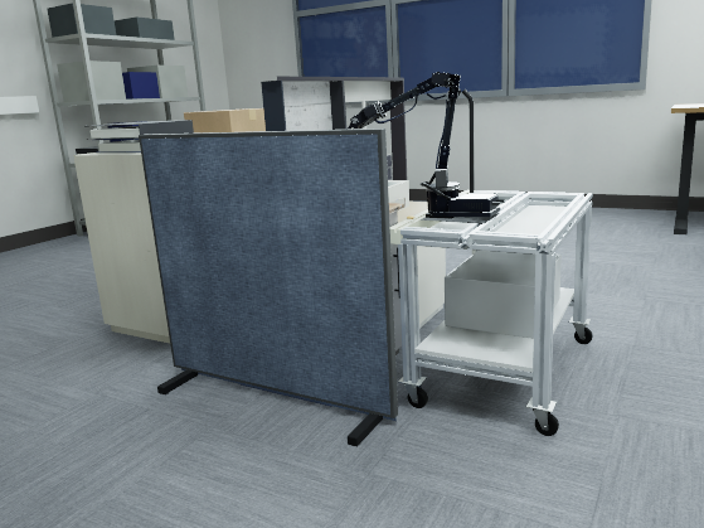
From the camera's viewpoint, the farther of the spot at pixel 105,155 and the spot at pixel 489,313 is the spot at pixel 105,155.
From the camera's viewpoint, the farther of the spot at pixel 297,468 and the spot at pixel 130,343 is the spot at pixel 130,343.
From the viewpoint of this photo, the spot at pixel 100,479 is 1.46 m away.
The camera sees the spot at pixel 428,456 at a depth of 1.45 m.
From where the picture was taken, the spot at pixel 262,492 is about 1.37 m away.
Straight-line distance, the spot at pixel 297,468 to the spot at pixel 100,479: 0.49 m.
